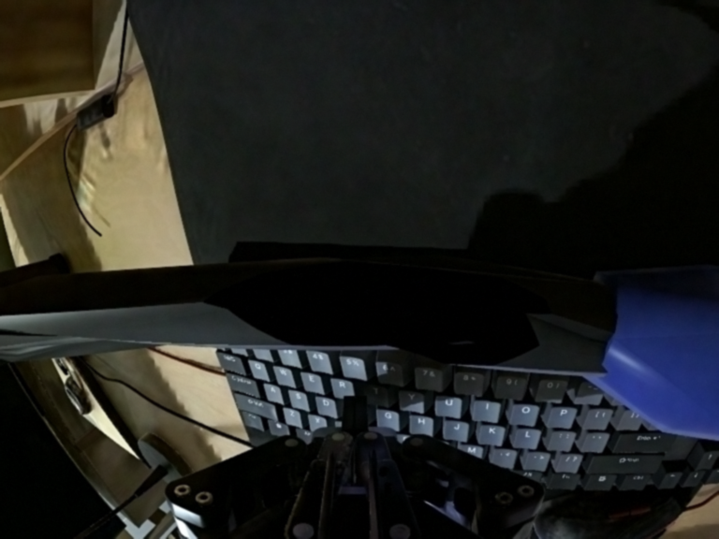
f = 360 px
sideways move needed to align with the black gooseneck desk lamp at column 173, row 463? 10.3 inches to the left
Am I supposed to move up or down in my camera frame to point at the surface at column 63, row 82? up
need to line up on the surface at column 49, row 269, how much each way 15.7 inches to the left / 2.3 inches up
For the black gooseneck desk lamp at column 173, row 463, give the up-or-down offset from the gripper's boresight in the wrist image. 8.8 inches down
